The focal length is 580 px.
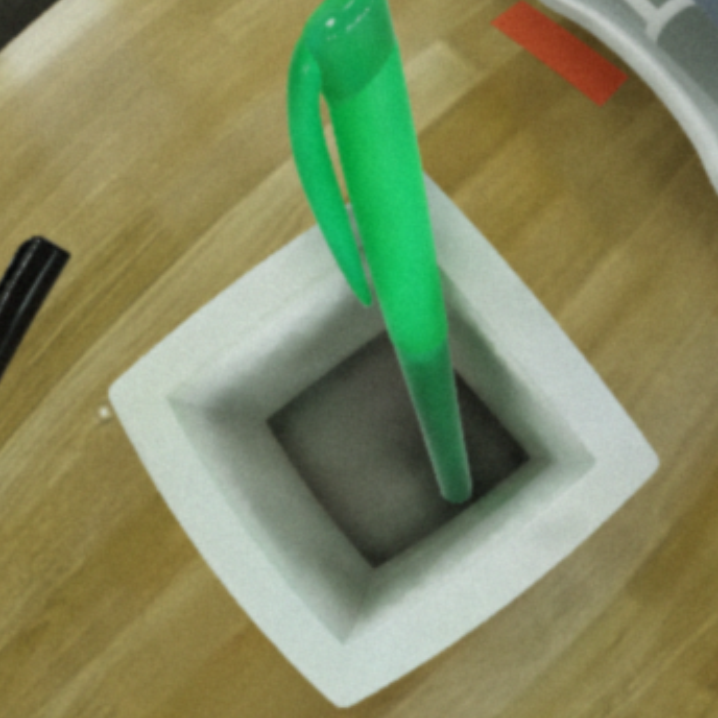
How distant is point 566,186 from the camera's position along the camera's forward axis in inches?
7.52

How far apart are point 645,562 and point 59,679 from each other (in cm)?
21.7

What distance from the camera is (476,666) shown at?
16.9 centimetres

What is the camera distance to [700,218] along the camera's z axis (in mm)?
184

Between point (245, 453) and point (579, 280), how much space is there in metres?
0.124

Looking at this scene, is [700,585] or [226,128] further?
[226,128]

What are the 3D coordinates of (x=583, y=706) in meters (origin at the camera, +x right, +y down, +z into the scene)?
(0.070, 0.121, 0.163)

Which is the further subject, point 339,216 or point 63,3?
point 63,3

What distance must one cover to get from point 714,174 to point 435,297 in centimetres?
9.5

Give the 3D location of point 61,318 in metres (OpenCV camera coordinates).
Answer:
(-0.114, -0.012, 0.202)

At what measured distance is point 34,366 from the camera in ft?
0.656

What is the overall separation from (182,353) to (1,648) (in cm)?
18.9

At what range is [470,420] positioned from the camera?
0.565 feet

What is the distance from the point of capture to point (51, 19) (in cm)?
23.0

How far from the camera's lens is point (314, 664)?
0.085 m

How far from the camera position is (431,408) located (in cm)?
12.2

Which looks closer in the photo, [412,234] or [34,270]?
[412,234]

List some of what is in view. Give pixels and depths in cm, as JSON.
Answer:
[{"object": "green marker", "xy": [443, 416], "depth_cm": 12.5}]
